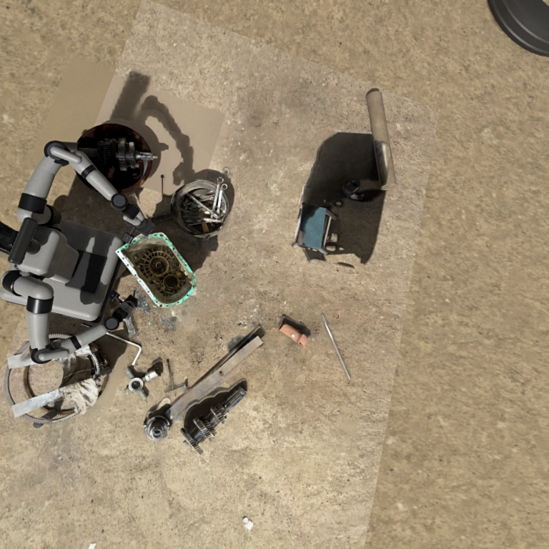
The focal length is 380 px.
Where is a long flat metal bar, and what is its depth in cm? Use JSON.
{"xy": [202, 388], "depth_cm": 214.7}
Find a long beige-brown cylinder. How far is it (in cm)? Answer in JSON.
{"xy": [387, 170], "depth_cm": 251.1}
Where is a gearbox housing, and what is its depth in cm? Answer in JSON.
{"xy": [141, 264], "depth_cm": 212.8}
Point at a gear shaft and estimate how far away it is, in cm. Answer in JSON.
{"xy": [219, 411], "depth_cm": 206.1}
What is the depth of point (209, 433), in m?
1.995
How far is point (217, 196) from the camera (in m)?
2.330
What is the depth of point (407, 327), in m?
2.472
